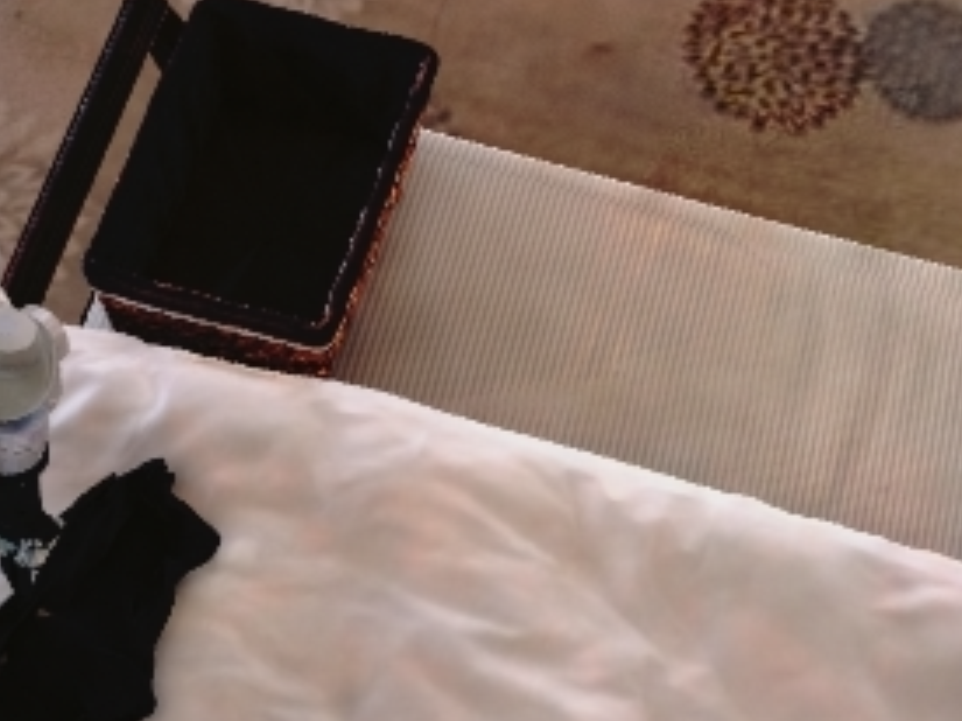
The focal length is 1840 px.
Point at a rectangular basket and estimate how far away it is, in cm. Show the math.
Position in the image: (253, 138)
Endpoints: (137, 135), (384, 231)
Apparent span = sqrt((384 - 137)^2 + (231 - 135)^2) = 265 px
Actual span: about 31.6 cm
Depth = focal length * actual span / apparent span = 1840 * 31.6 / 265 = 219.4 cm
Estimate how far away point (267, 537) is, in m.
2.034
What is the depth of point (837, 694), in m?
2.017
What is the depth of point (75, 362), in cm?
206.5
